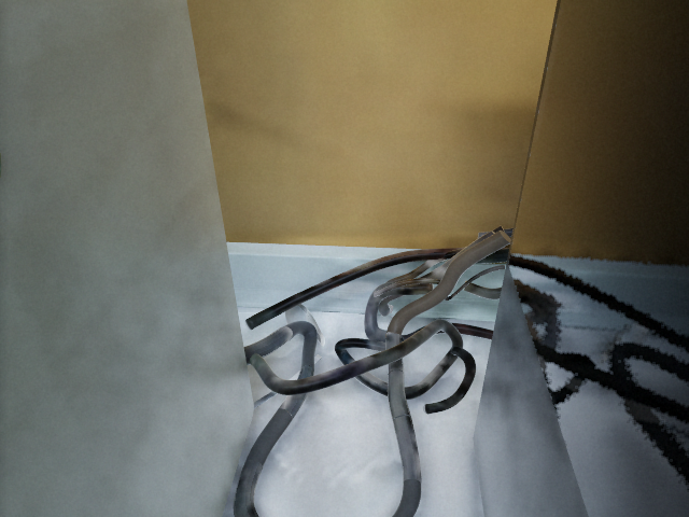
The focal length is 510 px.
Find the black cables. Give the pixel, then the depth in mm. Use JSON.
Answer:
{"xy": [253, 358], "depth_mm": 299}

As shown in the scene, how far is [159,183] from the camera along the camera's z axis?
171mm

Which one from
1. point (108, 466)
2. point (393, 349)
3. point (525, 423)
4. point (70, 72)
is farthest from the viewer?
point (393, 349)

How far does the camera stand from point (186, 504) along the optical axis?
0.21 meters

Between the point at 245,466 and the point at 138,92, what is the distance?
21.0cm

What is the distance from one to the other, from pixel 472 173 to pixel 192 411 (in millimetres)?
251

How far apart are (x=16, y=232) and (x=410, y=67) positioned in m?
0.28

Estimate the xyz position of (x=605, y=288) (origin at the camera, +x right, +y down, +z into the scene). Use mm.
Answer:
(64, 7, 126)

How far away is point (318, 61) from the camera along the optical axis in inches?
13.15

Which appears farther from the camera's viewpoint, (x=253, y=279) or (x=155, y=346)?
(x=253, y=279)

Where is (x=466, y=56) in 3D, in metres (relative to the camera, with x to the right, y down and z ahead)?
(0.077, -0.128, 0.323)

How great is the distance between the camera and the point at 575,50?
152 millimetres

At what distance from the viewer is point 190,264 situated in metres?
0.20

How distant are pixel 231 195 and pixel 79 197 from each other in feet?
0.89

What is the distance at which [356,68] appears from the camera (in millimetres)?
334

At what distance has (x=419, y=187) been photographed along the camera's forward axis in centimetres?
37.5

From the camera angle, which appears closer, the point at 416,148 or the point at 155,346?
the point at 155,346

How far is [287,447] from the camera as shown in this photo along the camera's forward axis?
307 millimetres
